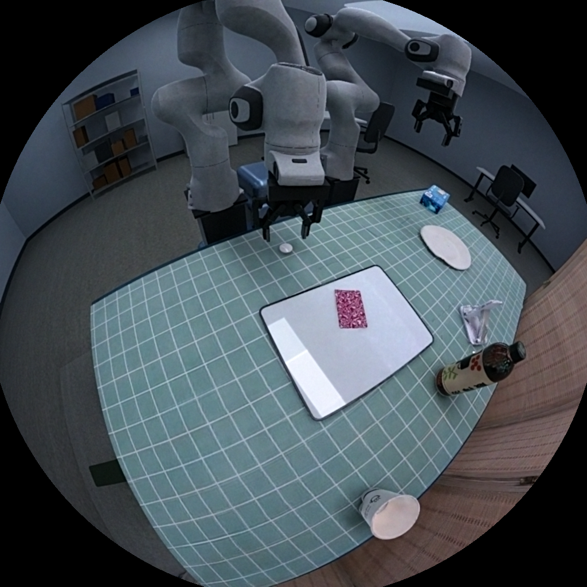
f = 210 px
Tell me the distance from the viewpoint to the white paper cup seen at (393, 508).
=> 17 centimetres
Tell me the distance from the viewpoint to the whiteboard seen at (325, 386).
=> 31 centimetres
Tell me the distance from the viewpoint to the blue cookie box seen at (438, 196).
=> 68 centimetres
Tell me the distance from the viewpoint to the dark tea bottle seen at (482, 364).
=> 21 centimetres
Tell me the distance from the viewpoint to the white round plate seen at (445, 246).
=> 56 centimetres
